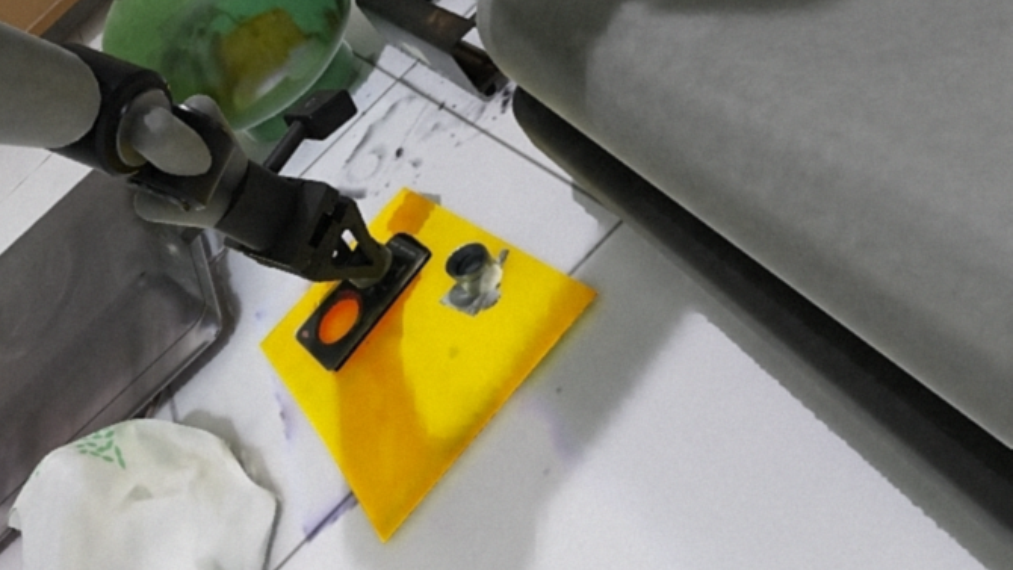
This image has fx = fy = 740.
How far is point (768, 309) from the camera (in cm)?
31.2
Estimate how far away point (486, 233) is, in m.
0.602
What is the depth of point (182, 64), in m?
0.776
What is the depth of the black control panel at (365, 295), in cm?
61.6
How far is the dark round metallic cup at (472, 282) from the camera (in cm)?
56.5
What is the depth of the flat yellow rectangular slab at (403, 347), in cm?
56.7
